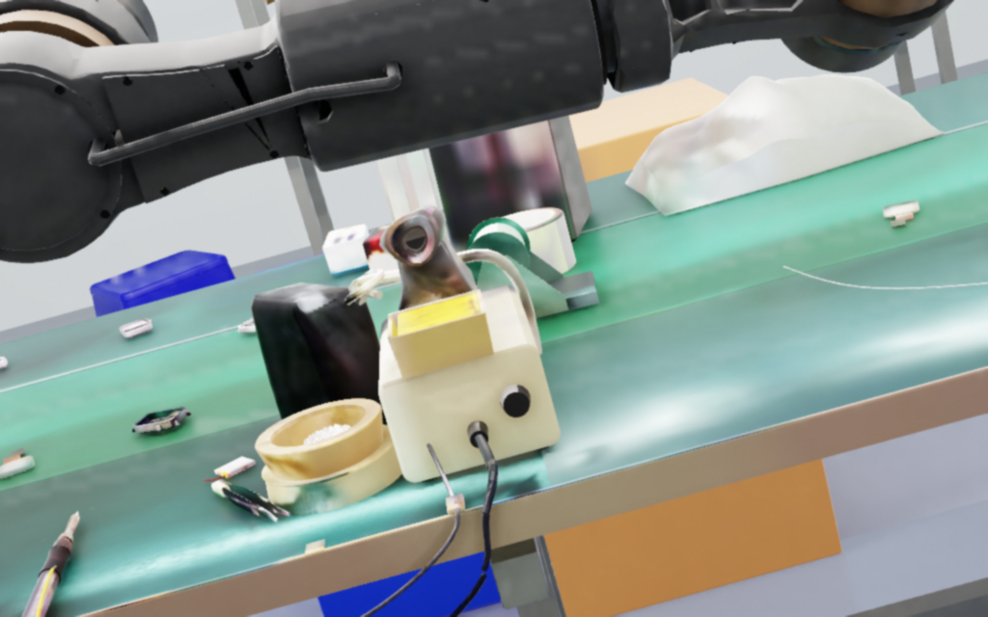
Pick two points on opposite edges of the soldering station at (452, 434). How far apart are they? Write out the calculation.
Actual size: about 11.7 cm
Edges: (389, 430), (556, 442)
Apparent size = sqrt((556 - 389)^2 + (442 - 430)^2) = 167 px
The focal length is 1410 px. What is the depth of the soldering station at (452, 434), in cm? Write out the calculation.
Distance from the camera = focal length * actual size / apparent size = 1410 * 11.7 / 167 = 98.8 cm
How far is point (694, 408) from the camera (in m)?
1.005
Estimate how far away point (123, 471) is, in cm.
121.1
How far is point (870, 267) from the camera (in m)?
1.205
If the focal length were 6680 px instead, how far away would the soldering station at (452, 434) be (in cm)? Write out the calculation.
Distance from the camera = focal length * actual size / apparent size = 6680 * 11.7 / 167 = 468.0 cm
